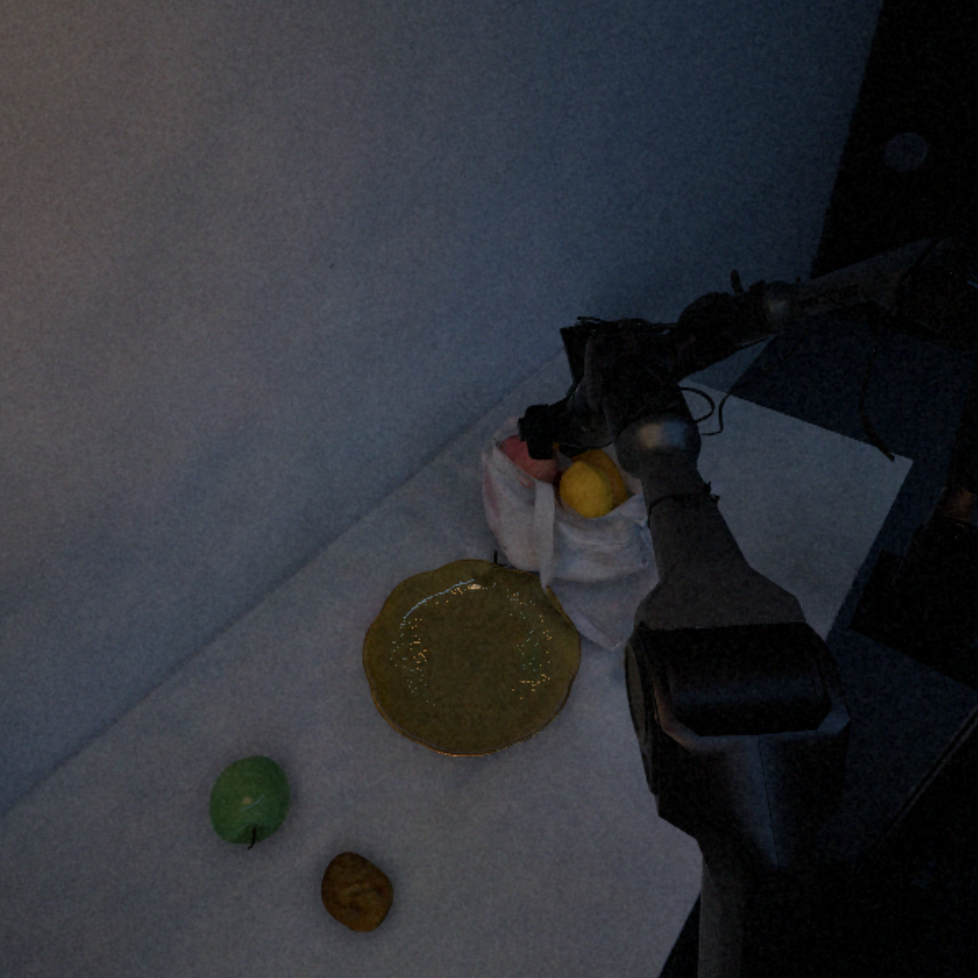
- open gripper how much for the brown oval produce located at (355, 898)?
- 2.6 inches
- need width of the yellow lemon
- 2.5 inches
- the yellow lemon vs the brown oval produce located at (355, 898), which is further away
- the yellow lemon
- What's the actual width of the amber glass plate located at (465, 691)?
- 9.6 inches
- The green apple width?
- 3.1 inches
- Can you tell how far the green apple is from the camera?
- 26.3 inches
